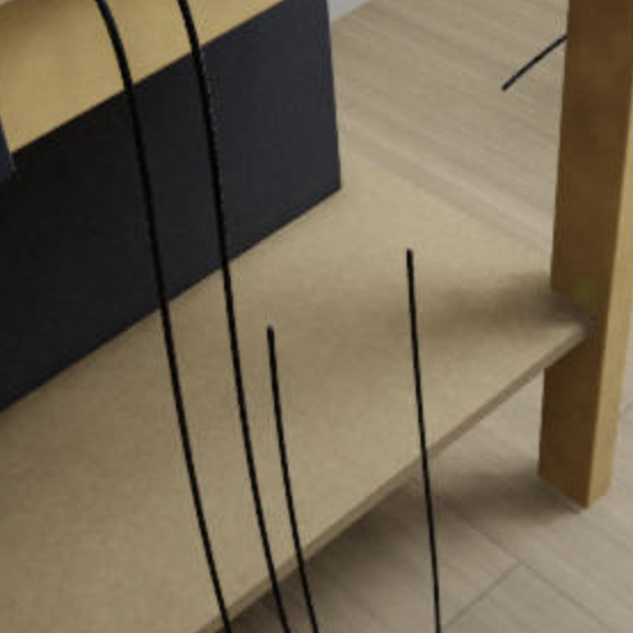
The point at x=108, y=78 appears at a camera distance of 24.7 inches.
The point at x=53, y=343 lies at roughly 44.6 inches from the camera.
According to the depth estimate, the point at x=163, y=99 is 42.5 inches from the camera.
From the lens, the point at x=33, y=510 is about 41.4 inches away.
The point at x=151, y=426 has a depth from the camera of 43.6 inches.
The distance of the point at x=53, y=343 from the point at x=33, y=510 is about 6.2 inches.
